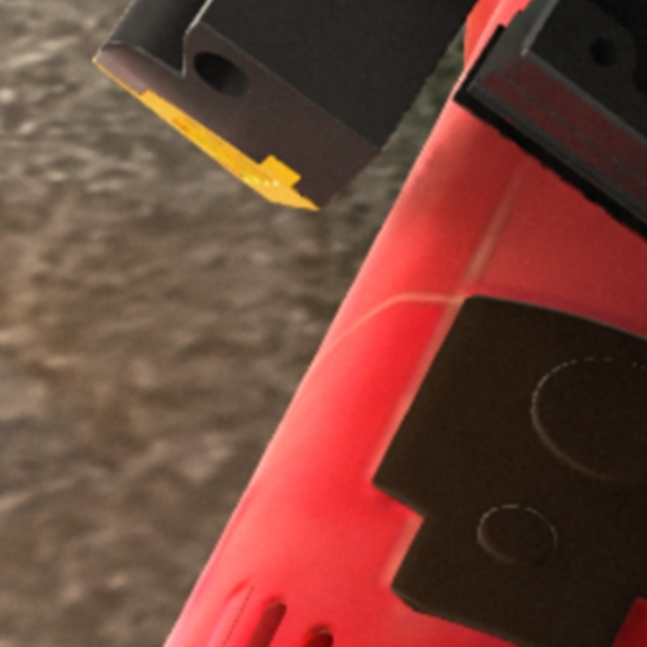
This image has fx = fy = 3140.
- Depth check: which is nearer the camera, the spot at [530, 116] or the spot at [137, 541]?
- The spot at [530, 116]
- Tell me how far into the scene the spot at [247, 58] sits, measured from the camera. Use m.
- 0.28 meters
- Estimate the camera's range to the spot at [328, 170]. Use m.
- 0.29 meters
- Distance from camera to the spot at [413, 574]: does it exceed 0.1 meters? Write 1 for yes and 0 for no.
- 1
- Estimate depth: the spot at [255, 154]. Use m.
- 0.29 meters
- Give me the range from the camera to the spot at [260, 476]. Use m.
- 0.32 meters
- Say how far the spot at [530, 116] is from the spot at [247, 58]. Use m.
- 0.03 meters
